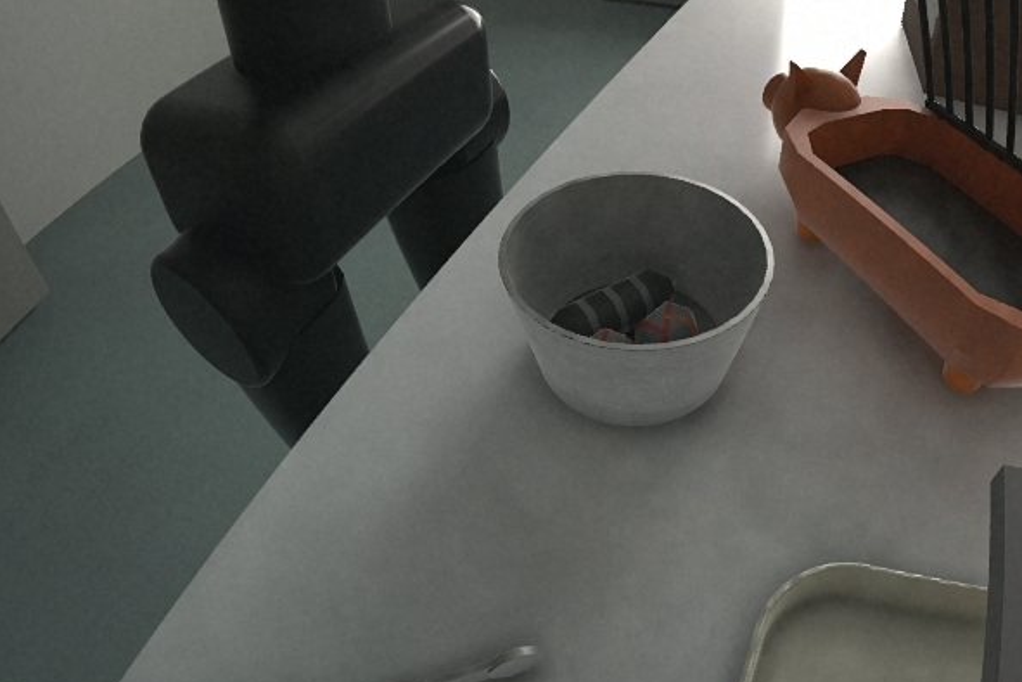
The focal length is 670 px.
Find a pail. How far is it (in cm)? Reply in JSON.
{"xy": [559, 234], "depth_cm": 31.0}
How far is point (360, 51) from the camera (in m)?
0.420
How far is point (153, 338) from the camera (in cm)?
129.9
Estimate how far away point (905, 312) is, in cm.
29.5
